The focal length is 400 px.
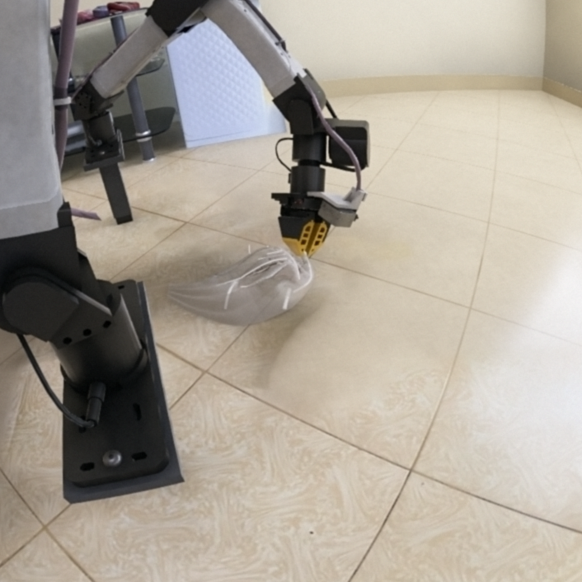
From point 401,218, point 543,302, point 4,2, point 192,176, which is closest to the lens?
point 4,2

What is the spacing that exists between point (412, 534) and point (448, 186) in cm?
77.5

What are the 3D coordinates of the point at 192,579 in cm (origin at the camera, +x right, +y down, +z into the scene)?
(-7.7, 28.5, 31.3)

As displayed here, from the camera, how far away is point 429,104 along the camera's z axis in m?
1.47

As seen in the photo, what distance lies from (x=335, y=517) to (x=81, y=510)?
10.83 inches

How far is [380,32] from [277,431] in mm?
1639

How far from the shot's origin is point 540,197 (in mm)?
854

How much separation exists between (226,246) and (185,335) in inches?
9.01

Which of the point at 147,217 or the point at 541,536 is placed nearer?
the point at 541,536

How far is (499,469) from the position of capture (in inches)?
15.47

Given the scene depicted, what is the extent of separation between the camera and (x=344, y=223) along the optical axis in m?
0.57

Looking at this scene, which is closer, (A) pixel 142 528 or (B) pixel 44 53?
(B) pixel 44 53

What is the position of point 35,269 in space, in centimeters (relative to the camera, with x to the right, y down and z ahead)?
(-13.1, -1.0, 17.6)

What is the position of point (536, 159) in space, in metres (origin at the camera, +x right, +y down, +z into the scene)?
(0.775, -0.369, 1.033)

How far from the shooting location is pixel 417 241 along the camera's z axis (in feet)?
2.40

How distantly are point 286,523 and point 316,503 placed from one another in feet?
0.12

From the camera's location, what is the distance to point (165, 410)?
26.1 centimetres

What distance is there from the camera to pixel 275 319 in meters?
0.59

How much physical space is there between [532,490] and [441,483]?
0.380 ft

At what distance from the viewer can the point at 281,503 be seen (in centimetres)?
38.2

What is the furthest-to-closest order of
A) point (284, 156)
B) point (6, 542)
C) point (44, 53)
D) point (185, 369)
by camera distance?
point (284, 156), point (185, 369), point (6, 542), point (44, 53)

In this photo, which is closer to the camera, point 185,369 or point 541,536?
point 541,536

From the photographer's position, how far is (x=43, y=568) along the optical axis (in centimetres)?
29.4
